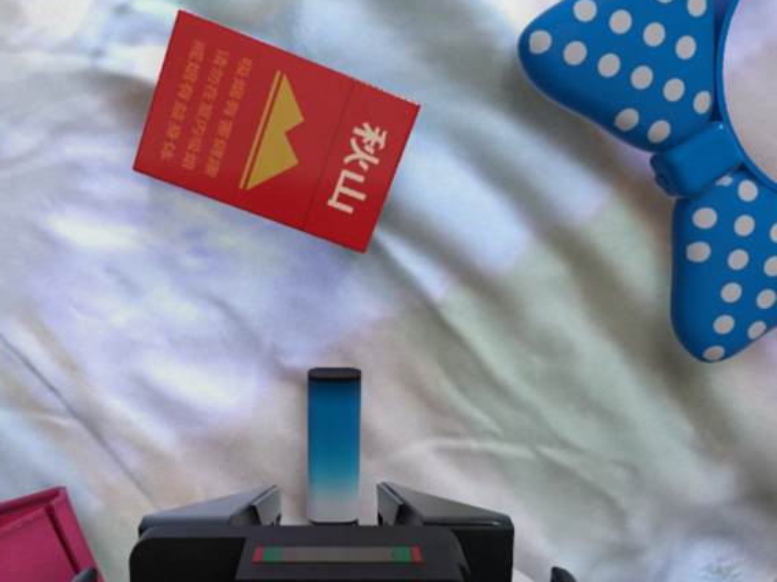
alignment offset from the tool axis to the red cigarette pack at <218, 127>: 3.8cm to the left; 13.1cm up
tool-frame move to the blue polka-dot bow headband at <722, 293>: 15.0cm to the right; 7.2cm up; 2.9cm forward
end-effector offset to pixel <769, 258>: 16.6cm to the right; 8.5cm up; 2.8cm forward
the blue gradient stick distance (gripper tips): 3.4cm
